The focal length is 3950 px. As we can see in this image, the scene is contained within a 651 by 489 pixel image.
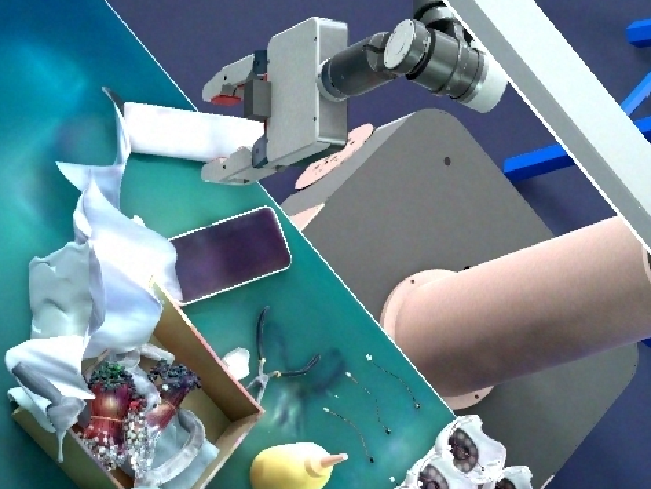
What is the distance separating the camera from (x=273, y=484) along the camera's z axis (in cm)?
444.5

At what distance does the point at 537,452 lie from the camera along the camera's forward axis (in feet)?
17.510

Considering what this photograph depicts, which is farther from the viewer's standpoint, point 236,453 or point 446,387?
point 446,387

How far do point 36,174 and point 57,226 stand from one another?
6.3cm

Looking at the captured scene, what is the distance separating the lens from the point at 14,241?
439.4cm

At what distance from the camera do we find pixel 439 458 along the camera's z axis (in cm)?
458.0

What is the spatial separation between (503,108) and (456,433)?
116.8 cm

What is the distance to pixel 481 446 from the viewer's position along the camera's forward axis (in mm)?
4638

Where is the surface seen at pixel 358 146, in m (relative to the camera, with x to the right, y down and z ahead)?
(0.045, -0.134, 5.404)

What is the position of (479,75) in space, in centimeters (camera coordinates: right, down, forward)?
(16.2, -17.8, 415.0)

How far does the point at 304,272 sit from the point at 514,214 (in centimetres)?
86.8

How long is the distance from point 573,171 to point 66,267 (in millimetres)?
1569

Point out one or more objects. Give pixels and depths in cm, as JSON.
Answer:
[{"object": "yellow squeeze bottle", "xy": [275, 470], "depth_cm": 443.6}, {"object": "black handled pliers", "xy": [259, 379], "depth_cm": 450.9}, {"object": "crumpled plastic bag", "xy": [86, 320], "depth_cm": 429.7}, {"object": "dark phone", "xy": [237, 250], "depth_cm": 452.2}]

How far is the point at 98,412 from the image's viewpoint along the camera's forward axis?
4318 millimetres

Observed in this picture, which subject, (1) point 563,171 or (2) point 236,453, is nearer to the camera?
(2) point 236,453

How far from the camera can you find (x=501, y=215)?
17.660ft

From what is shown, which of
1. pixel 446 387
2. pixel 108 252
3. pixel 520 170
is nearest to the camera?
pixel 108 252

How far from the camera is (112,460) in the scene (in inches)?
170.71
